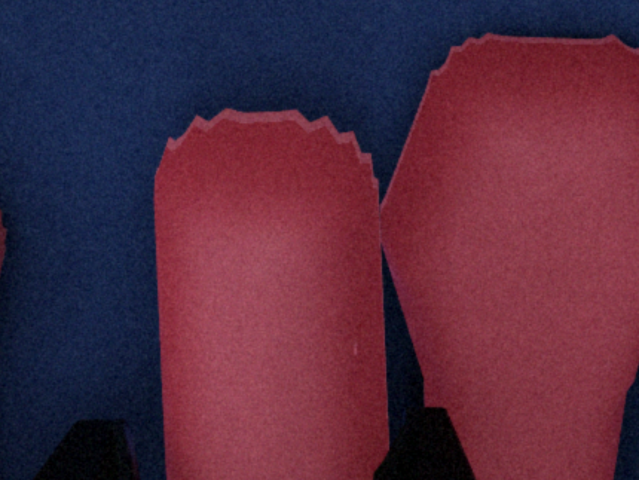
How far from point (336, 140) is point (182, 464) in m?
0.030

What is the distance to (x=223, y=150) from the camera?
112 millimetres

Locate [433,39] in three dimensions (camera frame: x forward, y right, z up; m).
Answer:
(0.140, 0.010, 0.018)

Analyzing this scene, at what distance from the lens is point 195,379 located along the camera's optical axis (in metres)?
0.118

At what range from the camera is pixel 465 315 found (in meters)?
0.139

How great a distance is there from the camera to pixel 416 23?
0.456 ft

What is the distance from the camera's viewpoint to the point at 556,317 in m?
0.139

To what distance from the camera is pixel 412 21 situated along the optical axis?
0.455 ft

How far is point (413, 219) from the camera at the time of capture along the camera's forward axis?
0.139m

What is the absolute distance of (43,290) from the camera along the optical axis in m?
0.151

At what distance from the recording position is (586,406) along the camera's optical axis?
144 mm

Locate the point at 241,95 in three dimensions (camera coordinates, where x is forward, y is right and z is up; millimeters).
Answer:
(142, -7, 13)

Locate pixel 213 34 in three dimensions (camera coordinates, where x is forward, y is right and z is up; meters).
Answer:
(0.140, -0.009, 0.018)

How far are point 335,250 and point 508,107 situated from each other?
0.092ft
